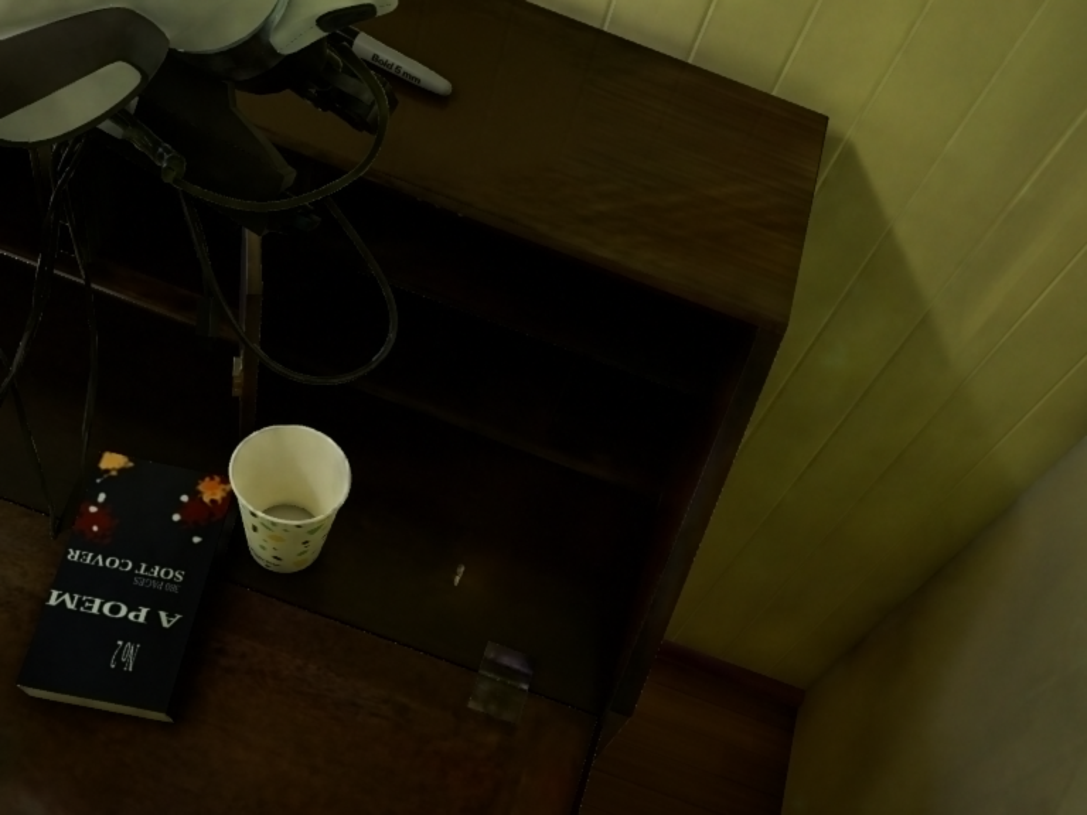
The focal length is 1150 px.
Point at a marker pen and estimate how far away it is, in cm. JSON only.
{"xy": [423, 79], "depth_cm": 91.8}
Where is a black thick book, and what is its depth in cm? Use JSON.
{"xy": [164, 586], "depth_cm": 88.1}
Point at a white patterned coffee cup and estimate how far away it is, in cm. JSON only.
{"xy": [290, 484], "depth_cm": 94.4}
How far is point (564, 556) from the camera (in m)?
1.009
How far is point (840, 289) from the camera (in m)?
1.223
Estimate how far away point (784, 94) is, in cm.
106.3
